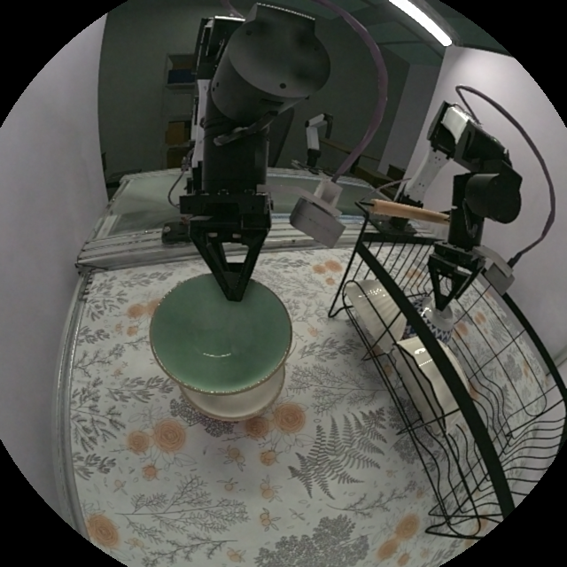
> Which of the surface at 191,183 and the surface at 289,513 is at the front, depth-wise?
Going with the surface at 289,513.
> What is the Euclidean distance between the surface at 250,485 and the light green container seen at 250,342?
Around 16.5 cm, point to point.
> From this vantage point, how far off is the surface at 240,438?
Roughly 20.8 cm.
> Based on this photo, what's the distance between the surface at 286,64 and the black wire dish rack seen at 406,307?
Approximately 21.3 cm.
> From the camera, how far is the surface at 89,434?
15.0 cm, roughly.
> Tell me how far into the scene the black wire dish rack seen at 406,307 sits, measured from the camera.
Around 19.2 cm.
> Say the depth of the light green container seen at 250,342.
The camera is 21.5 cm from the light green container seen at 250,342.
> For the surface at 250,485 and the surface at 286,64, how much farther from the camera is the first?
Close to 9.6 cm.
